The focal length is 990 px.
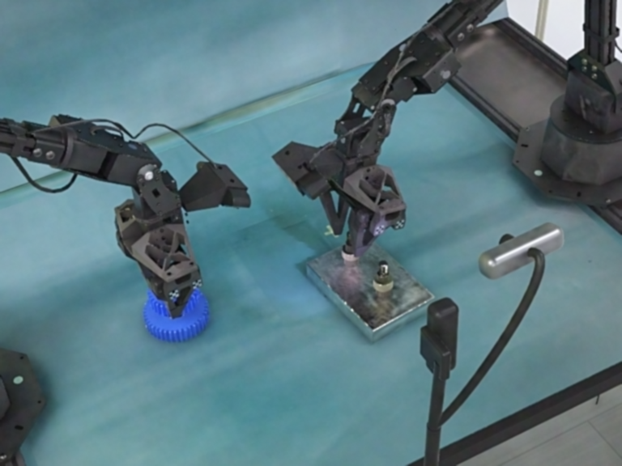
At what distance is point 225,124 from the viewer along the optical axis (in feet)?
5.284

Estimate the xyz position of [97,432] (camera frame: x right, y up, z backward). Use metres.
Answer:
(-0.253, -0.237, -1.176)

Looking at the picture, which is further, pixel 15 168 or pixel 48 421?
pixel 15 168

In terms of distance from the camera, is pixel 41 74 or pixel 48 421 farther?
pixel 41 74

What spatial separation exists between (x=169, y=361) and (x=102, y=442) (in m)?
0.137

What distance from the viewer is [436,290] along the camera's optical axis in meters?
1.324

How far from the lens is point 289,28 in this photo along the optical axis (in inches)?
63.63

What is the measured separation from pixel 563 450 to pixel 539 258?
1214 millimetres

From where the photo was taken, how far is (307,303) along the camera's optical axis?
4.313ft

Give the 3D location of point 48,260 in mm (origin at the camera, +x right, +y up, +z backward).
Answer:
(-369, -39, -1393)

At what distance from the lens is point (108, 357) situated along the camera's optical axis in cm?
126.1

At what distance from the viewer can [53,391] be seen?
1223 mm

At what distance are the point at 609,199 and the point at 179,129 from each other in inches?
26.56

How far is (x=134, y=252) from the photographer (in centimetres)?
116.2

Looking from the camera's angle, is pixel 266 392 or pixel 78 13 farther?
pixel 78 13

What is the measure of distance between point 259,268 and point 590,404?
1.012 meters

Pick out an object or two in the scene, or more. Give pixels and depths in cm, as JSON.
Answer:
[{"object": "metal base plate", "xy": [363, 299], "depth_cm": 128.1}]

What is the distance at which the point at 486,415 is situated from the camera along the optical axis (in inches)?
46.16
